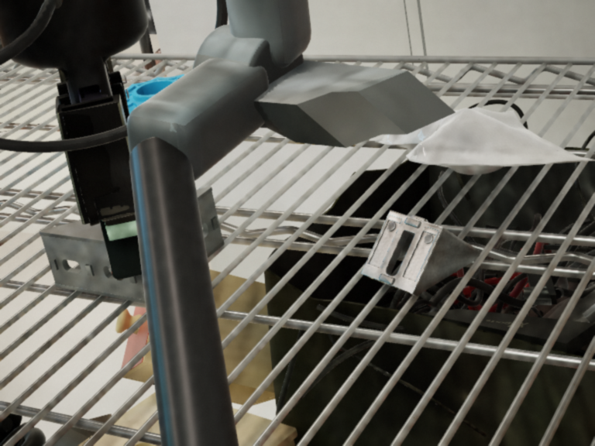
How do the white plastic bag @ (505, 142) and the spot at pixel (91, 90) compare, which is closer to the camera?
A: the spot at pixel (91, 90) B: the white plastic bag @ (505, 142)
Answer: A: the spot at pixel (91, 90)
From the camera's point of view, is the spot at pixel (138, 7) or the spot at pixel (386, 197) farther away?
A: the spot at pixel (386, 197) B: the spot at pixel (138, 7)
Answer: A: the spot at pixel (386, 197)
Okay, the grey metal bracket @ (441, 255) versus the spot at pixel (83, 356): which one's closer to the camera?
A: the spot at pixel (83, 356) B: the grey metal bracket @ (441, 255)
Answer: B: the grey metal bracket @ (441, 255)
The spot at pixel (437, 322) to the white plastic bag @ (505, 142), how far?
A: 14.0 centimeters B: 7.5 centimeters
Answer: A: 14.0 centimeters
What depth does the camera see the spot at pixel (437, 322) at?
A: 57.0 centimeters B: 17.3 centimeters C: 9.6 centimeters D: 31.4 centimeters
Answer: A: 57.0 centimeters
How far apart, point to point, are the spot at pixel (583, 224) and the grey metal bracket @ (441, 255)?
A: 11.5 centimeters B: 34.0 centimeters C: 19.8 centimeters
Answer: B: 34.0 centimeters
